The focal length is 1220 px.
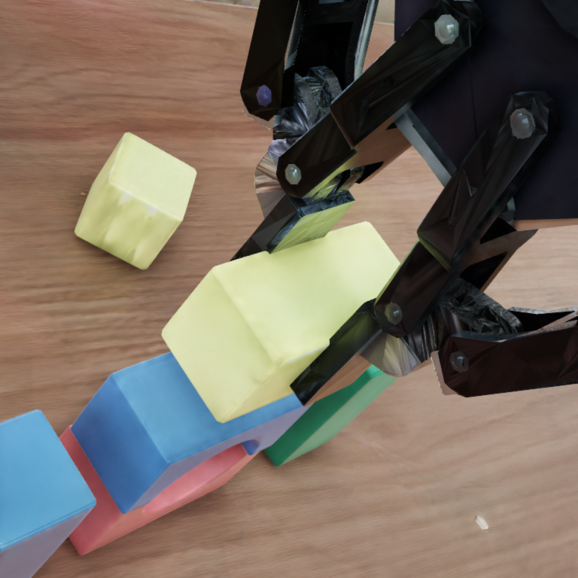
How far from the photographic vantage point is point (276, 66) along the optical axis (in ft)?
0.915

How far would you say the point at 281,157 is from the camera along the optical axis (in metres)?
0.285

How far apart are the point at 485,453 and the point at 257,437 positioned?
15.0 cm

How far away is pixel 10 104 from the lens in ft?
1.459

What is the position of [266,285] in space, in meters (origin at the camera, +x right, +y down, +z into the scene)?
(-0.005, -0.001, 0.290)

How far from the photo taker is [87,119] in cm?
46.2

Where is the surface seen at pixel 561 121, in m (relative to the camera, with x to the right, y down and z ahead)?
(0.053, -0.032, 0.236)

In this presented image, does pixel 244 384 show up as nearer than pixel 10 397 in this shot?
Yes

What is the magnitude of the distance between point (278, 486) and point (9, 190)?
137 mm

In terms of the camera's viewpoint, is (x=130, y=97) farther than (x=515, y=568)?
Yes

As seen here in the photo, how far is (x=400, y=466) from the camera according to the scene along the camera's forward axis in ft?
1.447

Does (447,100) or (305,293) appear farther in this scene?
(305,293)

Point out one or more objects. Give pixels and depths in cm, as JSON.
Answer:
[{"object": "long yellow block", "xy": [297, 308], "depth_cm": 29.1}, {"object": "small yellow block", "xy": [135, 190], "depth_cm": 40.7}]

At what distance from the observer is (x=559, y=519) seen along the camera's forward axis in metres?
0.470

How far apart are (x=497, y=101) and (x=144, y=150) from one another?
0.653 ft

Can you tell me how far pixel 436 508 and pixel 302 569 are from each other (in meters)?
0.069

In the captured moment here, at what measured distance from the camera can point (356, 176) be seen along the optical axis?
0.963 feet

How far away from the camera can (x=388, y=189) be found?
0.539 meters
